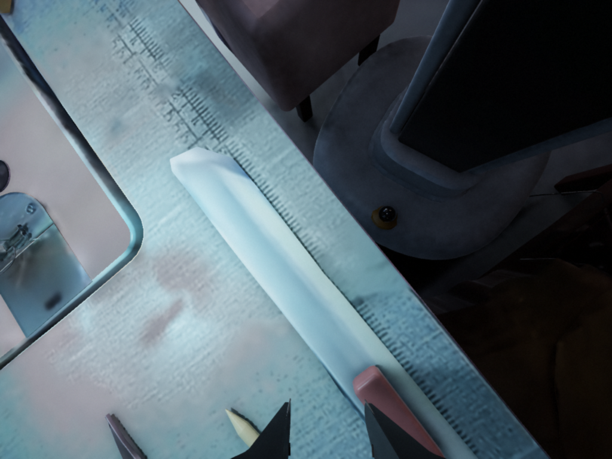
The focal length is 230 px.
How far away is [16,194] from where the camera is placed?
6.44 inches

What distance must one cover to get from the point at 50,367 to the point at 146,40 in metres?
0.234

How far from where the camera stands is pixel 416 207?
21.83 inches

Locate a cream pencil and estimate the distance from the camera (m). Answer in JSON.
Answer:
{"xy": [247, 433], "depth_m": 0.130}

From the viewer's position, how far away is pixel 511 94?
9.32 inches

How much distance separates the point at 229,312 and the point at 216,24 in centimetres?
83.9

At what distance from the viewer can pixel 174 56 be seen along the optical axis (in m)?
0.153

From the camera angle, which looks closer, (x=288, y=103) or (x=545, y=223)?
(x=288, y=103)

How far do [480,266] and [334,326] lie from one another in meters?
0.872

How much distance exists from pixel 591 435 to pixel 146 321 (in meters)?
0.466

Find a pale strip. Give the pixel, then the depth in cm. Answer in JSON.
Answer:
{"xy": [253, 236], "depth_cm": 13.4}

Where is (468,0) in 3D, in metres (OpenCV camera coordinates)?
(0.133, -0.187, 0.185)

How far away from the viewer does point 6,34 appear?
0.584 ft

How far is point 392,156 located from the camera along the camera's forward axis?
1.627 feet

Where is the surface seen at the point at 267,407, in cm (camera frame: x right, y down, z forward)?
(-2.3, 10.7, 13.6)

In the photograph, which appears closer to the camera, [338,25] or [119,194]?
[119,194]

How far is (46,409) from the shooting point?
154 mm

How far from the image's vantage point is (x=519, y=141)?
0.295m

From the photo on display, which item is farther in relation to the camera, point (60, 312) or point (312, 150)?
point (312, 150)
